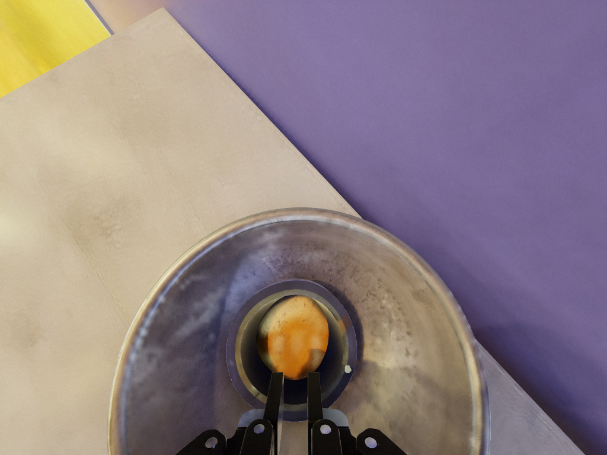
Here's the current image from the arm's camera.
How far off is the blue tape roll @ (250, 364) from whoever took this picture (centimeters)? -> 17.1
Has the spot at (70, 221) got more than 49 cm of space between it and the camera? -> No
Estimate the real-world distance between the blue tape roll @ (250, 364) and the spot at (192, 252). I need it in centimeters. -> 9.9
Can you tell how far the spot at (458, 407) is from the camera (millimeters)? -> 130
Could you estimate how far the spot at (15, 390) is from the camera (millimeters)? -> 184
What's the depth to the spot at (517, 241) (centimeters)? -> 11.7
